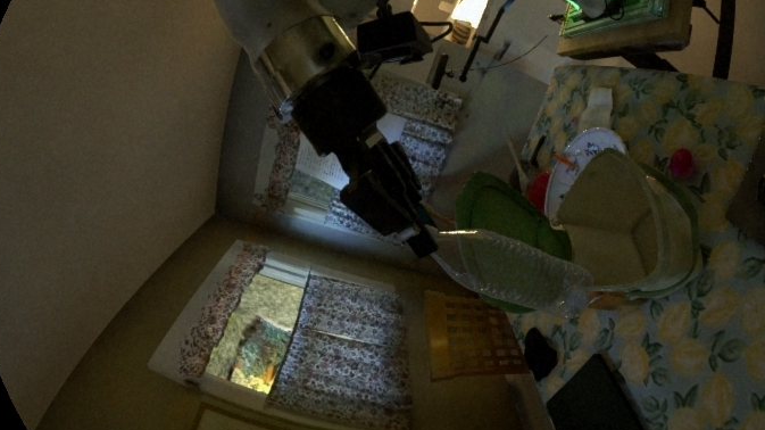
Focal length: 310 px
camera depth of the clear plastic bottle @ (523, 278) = 11 in
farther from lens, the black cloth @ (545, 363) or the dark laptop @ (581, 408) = the black cloth
